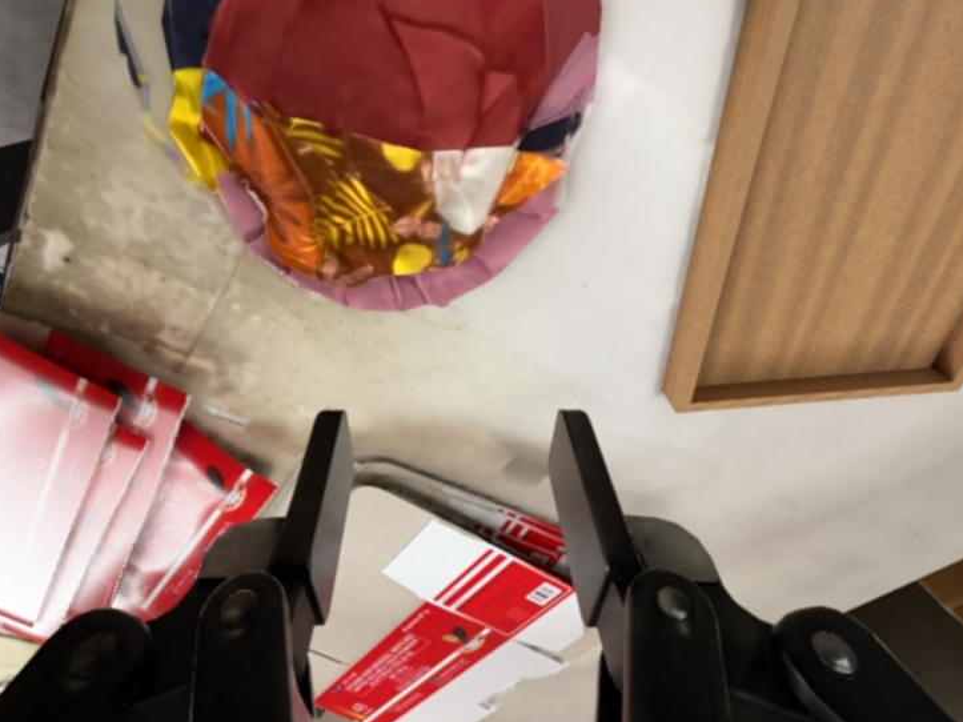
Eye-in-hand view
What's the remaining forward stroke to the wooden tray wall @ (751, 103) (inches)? 6.3 in.
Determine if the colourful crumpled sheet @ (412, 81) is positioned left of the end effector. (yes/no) Yes.
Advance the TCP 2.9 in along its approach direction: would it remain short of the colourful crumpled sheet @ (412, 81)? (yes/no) Yes.
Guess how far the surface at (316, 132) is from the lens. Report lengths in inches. 8.9 in.
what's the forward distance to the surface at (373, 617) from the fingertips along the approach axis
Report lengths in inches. 4.7 in.
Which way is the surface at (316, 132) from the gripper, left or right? Left.
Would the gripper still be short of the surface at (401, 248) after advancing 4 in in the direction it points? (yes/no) Yes.
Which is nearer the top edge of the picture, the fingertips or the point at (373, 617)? The fingertips.
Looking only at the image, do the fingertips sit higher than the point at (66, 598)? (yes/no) Yes.
